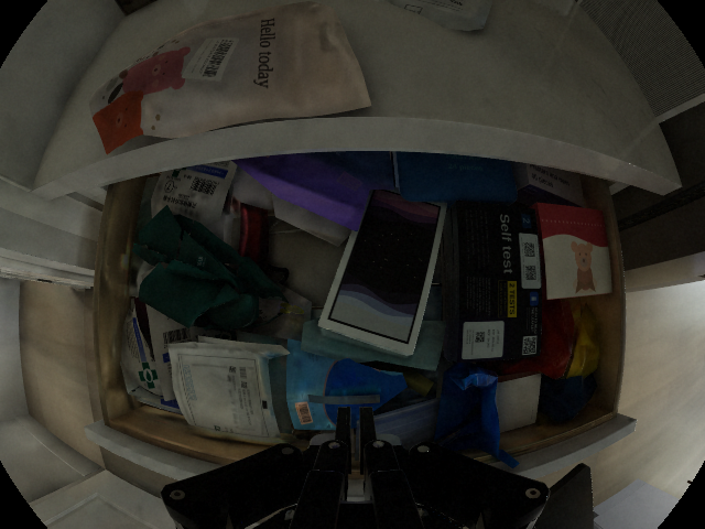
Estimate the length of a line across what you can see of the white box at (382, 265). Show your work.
Real span ≈ 9.5 cm
Edges: (343, 252), (431, 281)
Span in the image = √((431 − 343)² + (281 − 252)²) = 93 px
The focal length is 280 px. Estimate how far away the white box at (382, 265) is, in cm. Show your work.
Distance from the camera = focal length × real span / span in the image = 280 × 9.5 / 93 = 28.6 cm
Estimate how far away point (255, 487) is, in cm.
7.3
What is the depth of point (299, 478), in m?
0.086
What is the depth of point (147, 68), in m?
0.135
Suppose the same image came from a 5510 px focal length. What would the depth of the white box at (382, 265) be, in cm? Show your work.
Distance from the camera = focal length × real span / span in the image = 5510 × 9.5 / 93 = 562.8 cm
